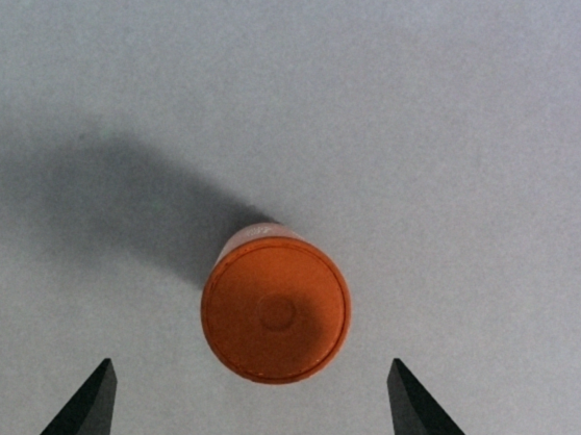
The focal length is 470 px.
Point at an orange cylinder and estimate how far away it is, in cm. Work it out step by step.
Pixel: (303, 323)
Edges: (210, 274), (343, 343)
Apparent size = sqrt((343 - 210)**2 + (343 - 274)**2) = 150 px
Physical size ~ 4.6 cm
Distance from the camera = focal length * physical size / apparent size = 470 * 4.6 / 150 = 14.4 cm
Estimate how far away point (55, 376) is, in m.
0.23
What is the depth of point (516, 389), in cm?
23.0
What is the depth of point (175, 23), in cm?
21.6
